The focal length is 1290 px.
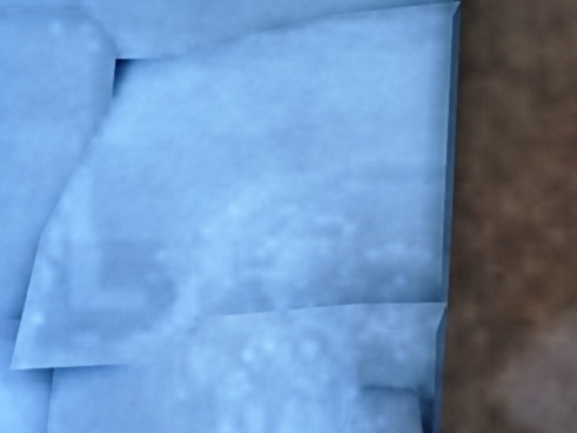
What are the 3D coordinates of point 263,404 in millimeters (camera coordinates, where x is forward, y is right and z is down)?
(228, -4, 33)

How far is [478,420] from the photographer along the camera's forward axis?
284mm

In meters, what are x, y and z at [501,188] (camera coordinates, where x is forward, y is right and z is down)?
(0.297, 0.049, -0.006)

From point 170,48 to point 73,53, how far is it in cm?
2.1

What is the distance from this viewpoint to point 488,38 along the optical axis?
1.003 ft

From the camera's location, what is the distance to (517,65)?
305 mm

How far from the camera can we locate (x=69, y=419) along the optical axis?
0.836 ft

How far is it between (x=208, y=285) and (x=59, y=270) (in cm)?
3.3

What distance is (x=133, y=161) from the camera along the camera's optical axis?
27.5cm

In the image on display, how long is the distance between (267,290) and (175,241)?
2.5 cm

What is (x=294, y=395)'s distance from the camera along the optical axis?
22.2 cm

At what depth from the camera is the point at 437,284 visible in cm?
23.1

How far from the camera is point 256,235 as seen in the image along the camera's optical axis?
25.5 cm

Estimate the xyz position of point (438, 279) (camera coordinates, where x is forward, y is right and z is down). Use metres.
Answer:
(0.232, 0.027, 0.011)

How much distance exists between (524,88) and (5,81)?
118 millimetres

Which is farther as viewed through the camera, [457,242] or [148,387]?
[457,242]

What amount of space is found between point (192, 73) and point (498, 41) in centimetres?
7.5

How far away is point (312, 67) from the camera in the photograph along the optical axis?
27.5 centimetres
